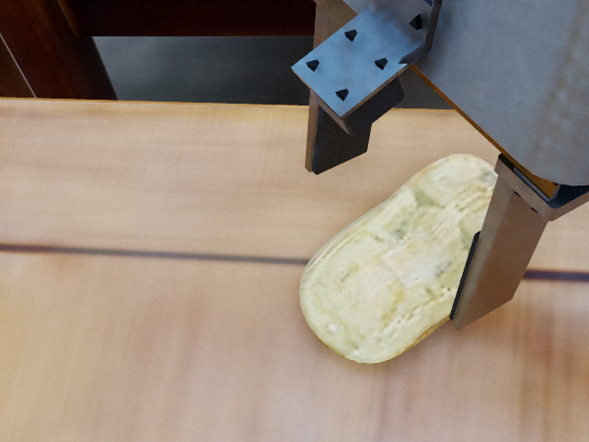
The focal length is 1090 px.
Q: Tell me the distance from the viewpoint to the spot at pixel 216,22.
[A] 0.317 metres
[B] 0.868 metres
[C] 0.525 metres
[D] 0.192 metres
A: [B] 0.868 metres
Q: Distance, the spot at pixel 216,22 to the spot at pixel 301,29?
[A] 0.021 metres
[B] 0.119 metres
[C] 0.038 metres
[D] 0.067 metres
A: [D] 0.067 metres
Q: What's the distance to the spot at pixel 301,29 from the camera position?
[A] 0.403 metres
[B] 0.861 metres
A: [B] 0.861 metres
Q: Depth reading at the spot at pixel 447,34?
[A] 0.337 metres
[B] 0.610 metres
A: [A] 0.337 metres
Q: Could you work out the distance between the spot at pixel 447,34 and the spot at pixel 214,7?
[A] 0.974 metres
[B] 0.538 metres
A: [B] 0.538 metres
